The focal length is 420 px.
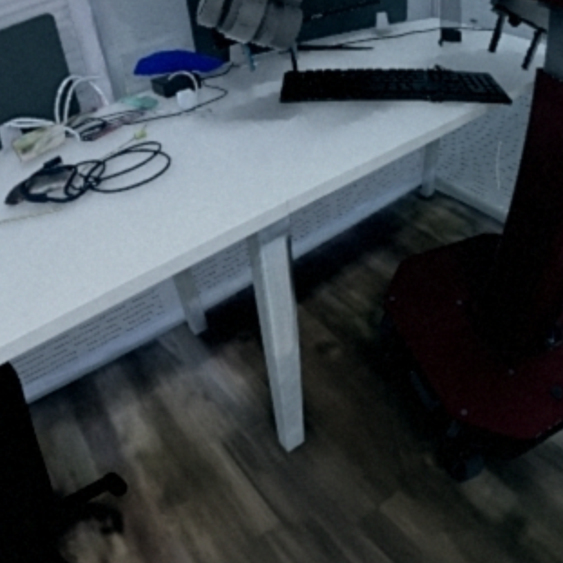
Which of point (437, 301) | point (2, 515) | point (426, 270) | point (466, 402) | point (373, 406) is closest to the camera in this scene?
point (2, 515)

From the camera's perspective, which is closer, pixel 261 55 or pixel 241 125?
pixel 241 125

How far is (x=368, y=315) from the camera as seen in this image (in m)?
1.317

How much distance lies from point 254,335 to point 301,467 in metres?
0.451

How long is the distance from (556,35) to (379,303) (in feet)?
3.266

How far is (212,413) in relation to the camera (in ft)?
3.635

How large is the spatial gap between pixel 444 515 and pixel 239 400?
0.614 metres

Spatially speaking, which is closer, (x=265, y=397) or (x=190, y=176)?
(x=190, y=176)

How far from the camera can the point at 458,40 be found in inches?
39.56

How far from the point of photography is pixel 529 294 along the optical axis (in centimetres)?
68.7

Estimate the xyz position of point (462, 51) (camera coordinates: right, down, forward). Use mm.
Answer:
(496, -590, 939)

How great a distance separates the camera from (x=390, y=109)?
663mm

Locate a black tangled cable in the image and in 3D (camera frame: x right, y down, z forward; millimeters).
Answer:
[51, 169], at (-358, -170, 577)

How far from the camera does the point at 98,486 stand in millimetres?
879

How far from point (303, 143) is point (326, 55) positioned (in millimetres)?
513

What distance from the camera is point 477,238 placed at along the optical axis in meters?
1.054

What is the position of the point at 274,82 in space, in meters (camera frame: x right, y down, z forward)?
(-0.010, -0.409, 0.809)

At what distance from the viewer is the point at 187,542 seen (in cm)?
85.1

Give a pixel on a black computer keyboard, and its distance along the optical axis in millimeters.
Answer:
[433,89], 683 millimeters
